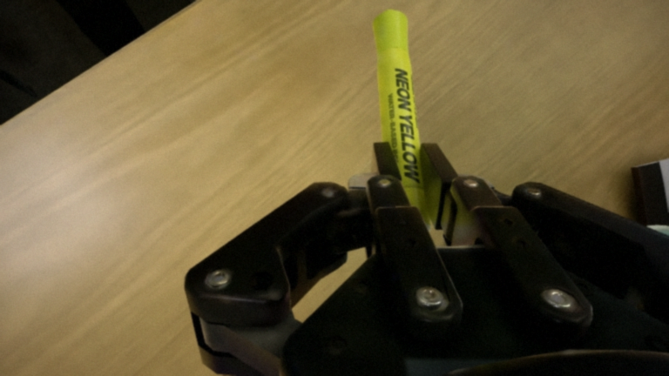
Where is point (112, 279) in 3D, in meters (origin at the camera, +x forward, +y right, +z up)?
(0.253, -0.147, -0.061)

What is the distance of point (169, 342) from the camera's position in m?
0.256

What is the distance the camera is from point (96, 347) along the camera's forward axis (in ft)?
0.813

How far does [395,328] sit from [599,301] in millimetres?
46

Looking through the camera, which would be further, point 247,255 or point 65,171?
point 65,171

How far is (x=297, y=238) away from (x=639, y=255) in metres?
0.087

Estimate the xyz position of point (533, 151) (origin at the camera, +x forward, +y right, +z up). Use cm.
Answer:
(32.0, 16.7, 3.0)

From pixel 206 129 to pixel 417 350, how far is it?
9.35 inches

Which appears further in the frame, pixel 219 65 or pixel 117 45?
pixel 117 45

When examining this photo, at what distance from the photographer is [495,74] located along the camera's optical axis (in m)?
0.319

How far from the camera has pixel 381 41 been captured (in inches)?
7.57

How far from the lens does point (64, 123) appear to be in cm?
25.4

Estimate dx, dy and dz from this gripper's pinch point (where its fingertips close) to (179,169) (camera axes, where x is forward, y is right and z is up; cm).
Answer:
(9.4, -13.8, 0.1)

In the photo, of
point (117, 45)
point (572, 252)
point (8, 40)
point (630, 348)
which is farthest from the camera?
point (8, 40)

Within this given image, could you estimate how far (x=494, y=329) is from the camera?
0.076 metres

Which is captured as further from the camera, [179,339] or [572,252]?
[179,339]

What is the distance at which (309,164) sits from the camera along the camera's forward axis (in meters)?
0.284

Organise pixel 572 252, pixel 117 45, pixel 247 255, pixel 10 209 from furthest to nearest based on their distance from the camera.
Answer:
pixel 117 45 → pixel 10 209 → pixel 572 252 → pixel 247 255

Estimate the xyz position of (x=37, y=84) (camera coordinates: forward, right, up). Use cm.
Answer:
(92.7, -72.1, 25.0)

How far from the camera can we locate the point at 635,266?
9.6 centimetres

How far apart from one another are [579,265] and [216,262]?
0.333 feet

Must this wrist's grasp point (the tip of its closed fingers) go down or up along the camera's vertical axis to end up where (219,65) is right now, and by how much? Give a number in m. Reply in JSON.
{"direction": "up", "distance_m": 0.077}

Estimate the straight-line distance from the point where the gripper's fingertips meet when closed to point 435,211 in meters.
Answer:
0.035

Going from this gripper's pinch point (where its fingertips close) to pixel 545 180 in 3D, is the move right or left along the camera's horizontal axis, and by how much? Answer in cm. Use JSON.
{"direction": "right", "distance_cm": 14.6}

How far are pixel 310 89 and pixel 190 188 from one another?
0.113m

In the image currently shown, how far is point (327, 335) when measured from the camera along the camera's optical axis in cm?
7.5

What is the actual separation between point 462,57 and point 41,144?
0.314m
